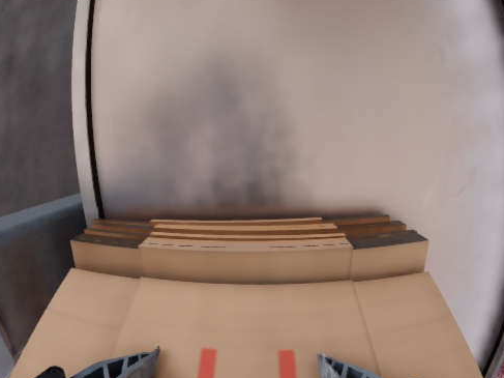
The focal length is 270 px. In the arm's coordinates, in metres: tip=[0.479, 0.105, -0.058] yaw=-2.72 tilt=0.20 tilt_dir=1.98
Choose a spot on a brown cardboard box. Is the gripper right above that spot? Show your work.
Brown cardboard box: pixel (188, 264)
Spot straight below the gripper: (237, 341)
Gap right in the image ~ -0.034 m
Gap up in the image ~ 0.026 m
Image right, in the arm's axes = (cos(yaw), sin(yaw)) = (cos(-2.72), sin(-2.72)) = (-0.912, -0.409)
Image up, in the arm's axes = (-sin(yaw), cos(yaw)) = (0.409, -0.912)
Move = gap right * image right + gap up * image up = -0.034 * (-0.912, -0.409) + 0.026 * (0.409, -0.912) = (0.042, -0.010) m
New position = tip + move = (0.479, 0.105) + (0.042, -0.010) = (0.521, 0.095) m
Distance to move = sqrt(0.042**2 + (-0.010)**2) = 0.043 m
Lined up (within 0.02 m)? 0.043 >= 0.02, so no
